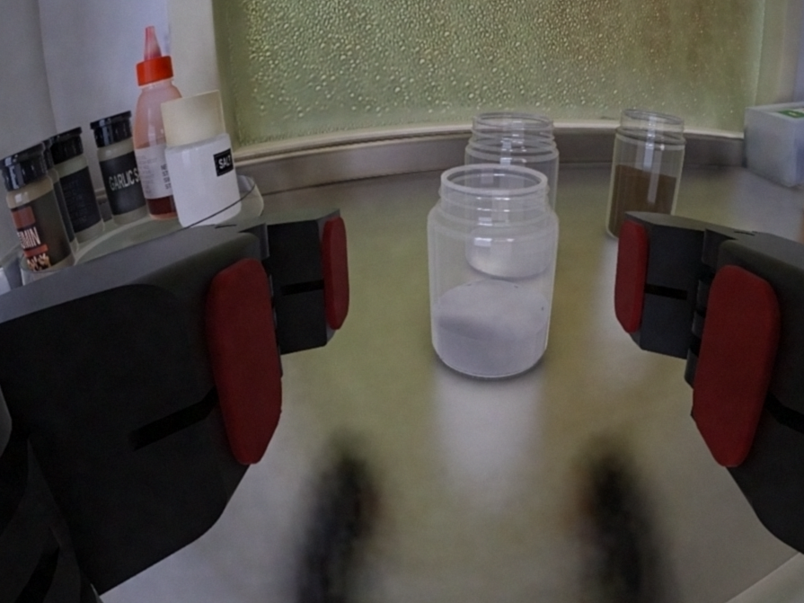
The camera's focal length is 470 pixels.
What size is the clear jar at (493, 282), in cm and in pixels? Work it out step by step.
Actual size ≈ 9.1 cm
Endpoints: (493, 163), (493, 380)
Size in the image = 380 - 163 = 217 px
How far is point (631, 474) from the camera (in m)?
0.154
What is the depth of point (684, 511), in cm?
14.0
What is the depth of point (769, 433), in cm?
6.2
